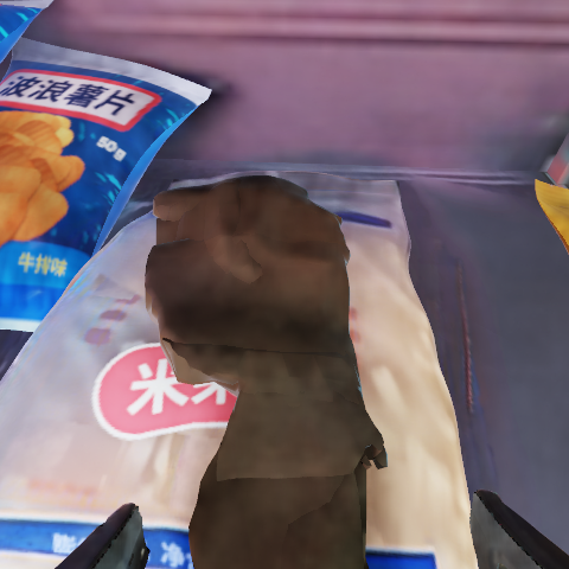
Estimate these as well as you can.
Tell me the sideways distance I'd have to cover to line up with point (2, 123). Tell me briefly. Roughly 0.170 meters left.
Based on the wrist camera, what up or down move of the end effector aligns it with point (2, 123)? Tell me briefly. Roughly 0.104 meters up.
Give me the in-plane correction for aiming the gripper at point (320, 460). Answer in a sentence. Shift it 0.003 meters right and 0.012 meters up.
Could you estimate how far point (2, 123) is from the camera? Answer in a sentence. It's roughly 0.200 meters from the lens.
